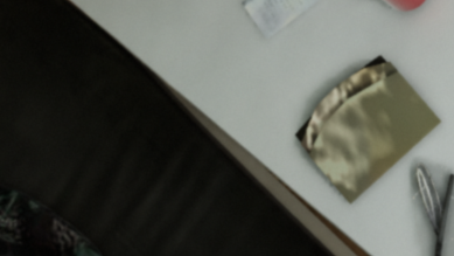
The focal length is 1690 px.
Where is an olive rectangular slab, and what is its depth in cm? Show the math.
Location: (358, 140)
Edge pixels: (319, 167), (410, 85)
Size in the image = sqrt((410 - 319)**2 + (167 - 85)**2) = 122 px
Actual size ~ 16.4 cm
Depth = focal length * actual size / size in the image = 1690 * 16.4 / 122 = 227.2 cm
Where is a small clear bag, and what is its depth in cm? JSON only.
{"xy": [438, 181], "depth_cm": 216.2}
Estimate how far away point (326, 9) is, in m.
2.339
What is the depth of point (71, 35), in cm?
280.1
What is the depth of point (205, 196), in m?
2.573
